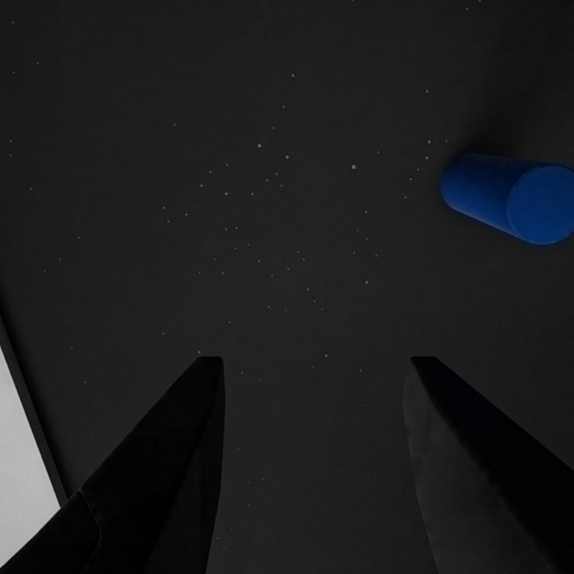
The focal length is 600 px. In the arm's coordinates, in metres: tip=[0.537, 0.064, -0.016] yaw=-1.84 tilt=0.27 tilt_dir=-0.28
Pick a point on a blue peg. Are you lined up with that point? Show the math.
Blue peg: at (488, 187)
Spot straight below the gripper: (295, 273)
Gap right in the image ≈ 0.040 m
Gap up in the image ≈ 0.028 m
Image right, in the arm's axes = (cos(yaw), sin(yaw)) = (cos(-1.84), sin(-1.84)) = (-0.266, -0.964)
Image up, in the arm's axes = (-sin(yaw), cos(yaw)) = (0.964, -0.266)
Move = gap right × image right + gap up × image up = 0.040 × (-0.266, -0.964) + 0.028 × (0.964, -0.266) = (0.016, -0.046) m
Goal = tip + move = (0.537, 0.064) + (0.016, -0.046) = (0.553, 0.018) m
Length of the move = √(0.016² + (-0.046)²) = 0.049 m
Lined up (within 0.02 m)? 0.049 ≥ 0.02, so no
